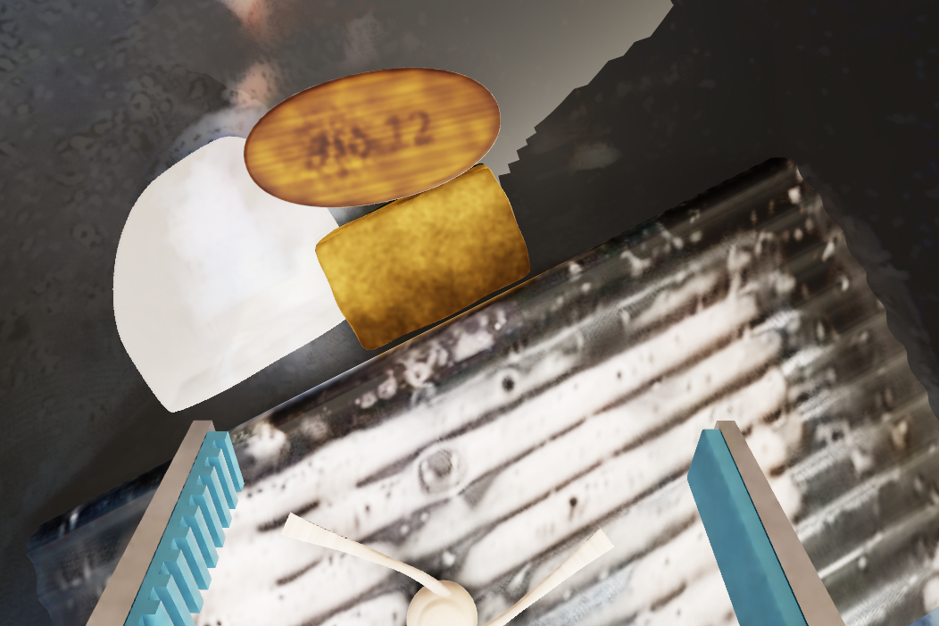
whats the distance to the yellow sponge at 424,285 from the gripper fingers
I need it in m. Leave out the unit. 0.223
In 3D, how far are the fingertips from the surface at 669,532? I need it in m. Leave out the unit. 0.193
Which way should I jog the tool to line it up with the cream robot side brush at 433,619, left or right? left
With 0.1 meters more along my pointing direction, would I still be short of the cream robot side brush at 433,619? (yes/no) no
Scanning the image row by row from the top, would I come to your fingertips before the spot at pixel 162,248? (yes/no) no
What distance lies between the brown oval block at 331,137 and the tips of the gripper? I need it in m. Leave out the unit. 0.220
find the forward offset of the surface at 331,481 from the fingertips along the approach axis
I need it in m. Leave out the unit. 0.089
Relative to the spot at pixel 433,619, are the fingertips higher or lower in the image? higher
